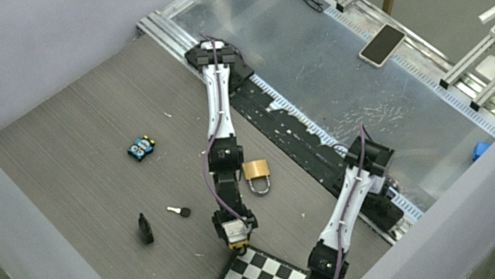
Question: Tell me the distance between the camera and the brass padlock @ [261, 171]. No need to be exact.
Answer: The scene depth at the brass padlock @ [261, 171] is 2.2 m.

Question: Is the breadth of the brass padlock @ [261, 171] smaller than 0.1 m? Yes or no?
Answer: yes

